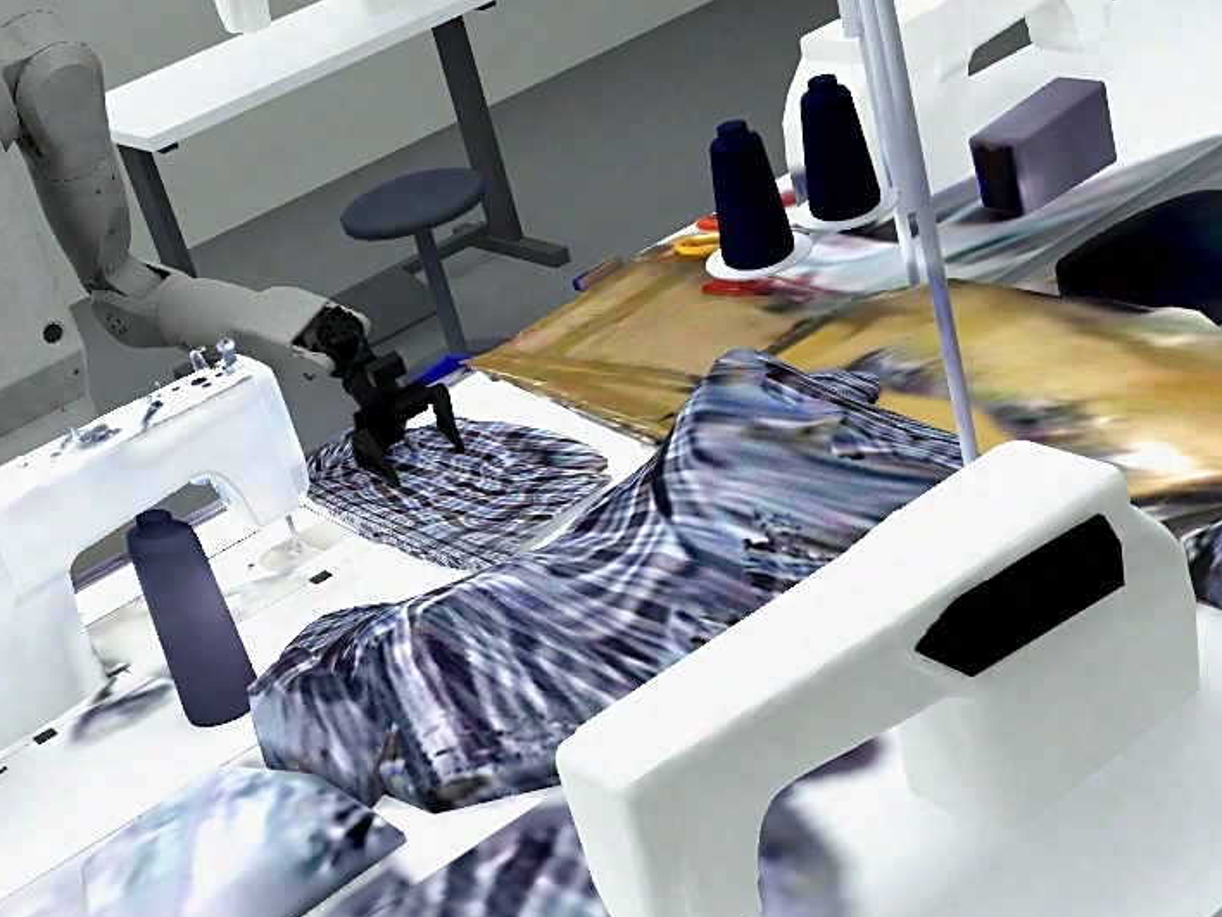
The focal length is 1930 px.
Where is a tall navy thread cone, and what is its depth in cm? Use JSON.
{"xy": [176, 591], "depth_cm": 195.2}
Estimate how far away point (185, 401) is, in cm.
213.5
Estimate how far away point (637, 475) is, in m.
2.070
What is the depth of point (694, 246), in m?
2.749
